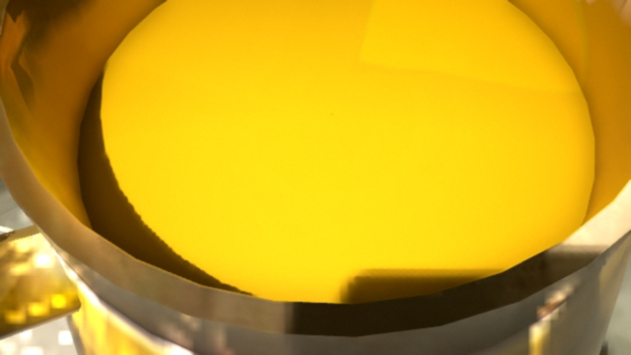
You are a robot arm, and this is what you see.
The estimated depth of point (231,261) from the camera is 7 centimetres.
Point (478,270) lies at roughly 7 centimetres from the camera.
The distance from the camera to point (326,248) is 7 centimetres.
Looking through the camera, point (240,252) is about 7 centimetres away.
